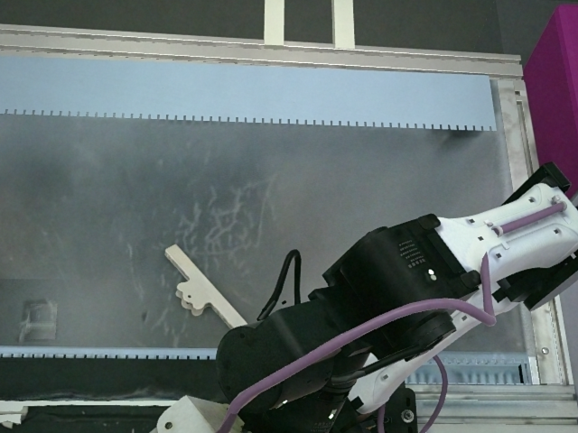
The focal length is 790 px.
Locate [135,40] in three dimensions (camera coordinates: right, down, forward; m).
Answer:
(-0.235, -0.270, 1.211)

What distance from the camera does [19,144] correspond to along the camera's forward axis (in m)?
1.104

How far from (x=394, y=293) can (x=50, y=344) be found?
59.1 cm

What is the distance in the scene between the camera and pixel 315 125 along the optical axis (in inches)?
45.14

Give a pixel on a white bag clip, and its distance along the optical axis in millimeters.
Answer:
(187, 291), 1000 millimeters

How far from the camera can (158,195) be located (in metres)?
1.081

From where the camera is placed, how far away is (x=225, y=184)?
43.08 inches

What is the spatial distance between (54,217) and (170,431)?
22.25 inches

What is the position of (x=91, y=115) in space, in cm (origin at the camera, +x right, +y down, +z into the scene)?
(-28.1, -14.5, 113.2)

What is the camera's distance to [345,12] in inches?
49.17

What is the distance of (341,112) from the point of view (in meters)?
1.159

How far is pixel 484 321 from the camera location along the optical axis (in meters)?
0.479

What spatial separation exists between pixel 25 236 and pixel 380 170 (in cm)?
49.0

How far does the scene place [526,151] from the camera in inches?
45.77

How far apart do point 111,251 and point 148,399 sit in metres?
0.204

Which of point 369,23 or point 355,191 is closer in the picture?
point 355,191

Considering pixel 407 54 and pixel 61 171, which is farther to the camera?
pixel 407 54

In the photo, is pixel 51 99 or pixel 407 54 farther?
pixel 407 54
